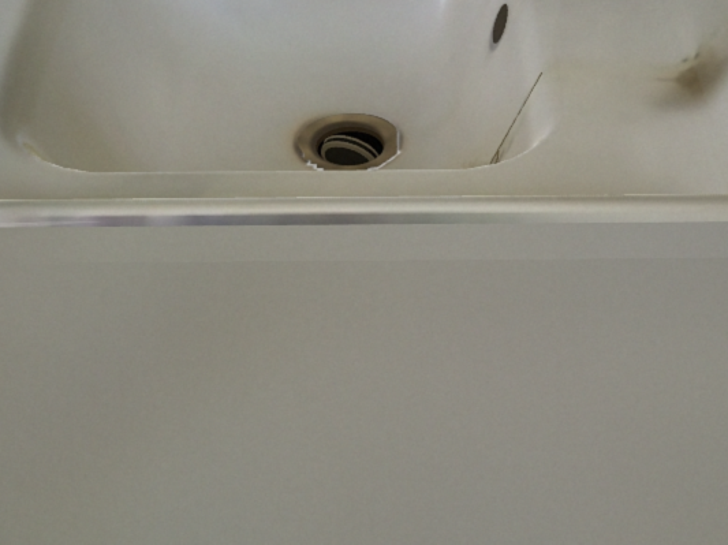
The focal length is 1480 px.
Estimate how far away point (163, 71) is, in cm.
96.2
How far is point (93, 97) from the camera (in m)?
0.852
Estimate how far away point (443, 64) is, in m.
0.992
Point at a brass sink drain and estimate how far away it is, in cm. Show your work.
Position in the image: (384, 129)
Edges: (298, 142), (397, 142)
Span in the image = 397 − 298 = 99 px
Actual span ≈ 6.4 cm
Depth = focal length × actual span ÷ span in the image = 1480 × 6.4 ÷ 99 = 95.7 cm
